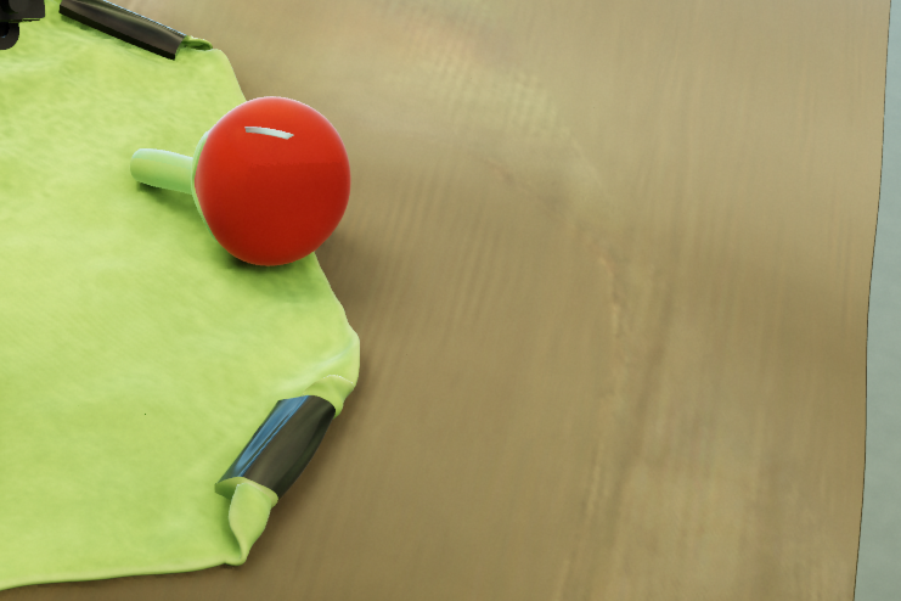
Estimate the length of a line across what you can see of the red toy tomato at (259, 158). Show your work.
True span: about 4.9 cm
Edge pixels: (206, 227), (303, 103)
Apparent span = sqrt((303 - 206)^2 + (227 - 103)^2) = 157 px
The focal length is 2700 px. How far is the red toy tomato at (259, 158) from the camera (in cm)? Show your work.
Distance = focal length * true span / apparent span = 2700 * 4.9 / 157 = 84.3 cm
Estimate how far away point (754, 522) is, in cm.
79.8
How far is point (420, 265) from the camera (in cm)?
87.9
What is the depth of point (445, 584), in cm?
76.0
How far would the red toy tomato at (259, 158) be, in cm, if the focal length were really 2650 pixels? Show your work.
Distance = focal length * true span / apparent span = 2650 * 4.9 / 157 = 82.7 cm
